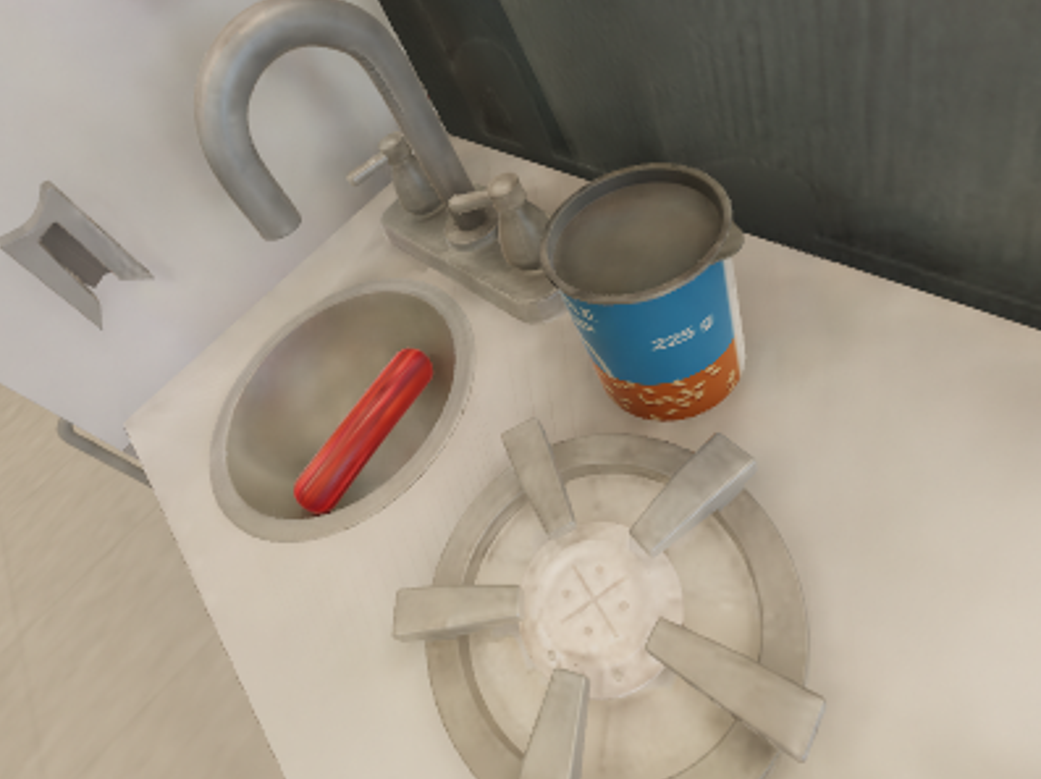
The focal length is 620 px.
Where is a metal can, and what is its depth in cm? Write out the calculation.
Pixel: (609, 234)
Edge pixels: (605, 173), (720, 403)
Size in pixels = √((720 - 605)² + (403 - 173)²) = 257 px
True size ≈ 10.0 cm
Depth = focal length × true size / size in pixels = 620 × 10.0 / 257 = 24.1 cm
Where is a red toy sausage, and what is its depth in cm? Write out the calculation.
Pixel: (381, 405)
Edge pixels: (304, 508), (422, 351)
Size in pixels = √((422 - 304)² + (508 - 351)²) = 196 px
True size ≈ 10.6 cm
Depth = focal length × true size / size in pixels = 620 × 10.6 / 196 = 33.5 cm
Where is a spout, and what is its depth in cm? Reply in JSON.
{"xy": [229, 145], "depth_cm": 23.8}
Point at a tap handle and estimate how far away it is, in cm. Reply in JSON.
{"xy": [510, 198], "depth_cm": 28.0}
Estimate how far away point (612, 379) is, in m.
0.240
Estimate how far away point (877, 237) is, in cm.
31.4
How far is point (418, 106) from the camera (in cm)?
28.2
